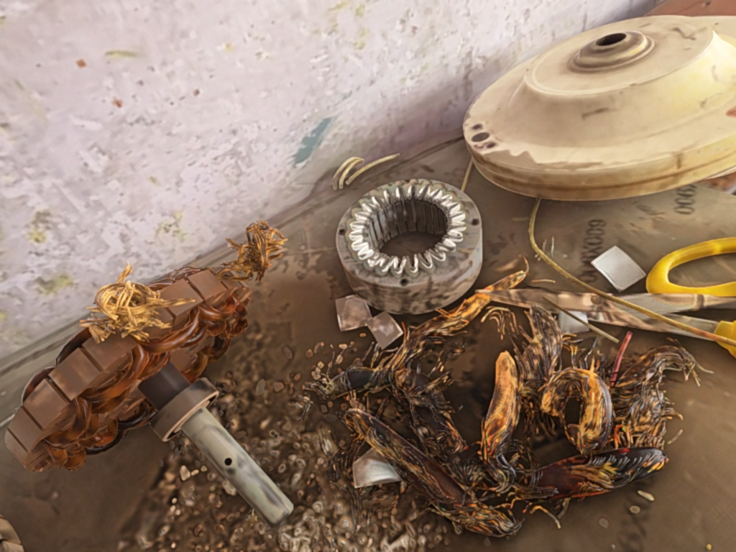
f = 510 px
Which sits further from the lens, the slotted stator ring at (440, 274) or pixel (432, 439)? the slotted stator ring at (440, 274)
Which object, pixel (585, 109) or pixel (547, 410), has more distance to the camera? pixel (585, 109)
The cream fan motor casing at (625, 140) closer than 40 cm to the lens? yes
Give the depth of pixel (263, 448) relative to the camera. about 28.4 cm
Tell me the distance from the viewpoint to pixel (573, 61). about 33.3 cm
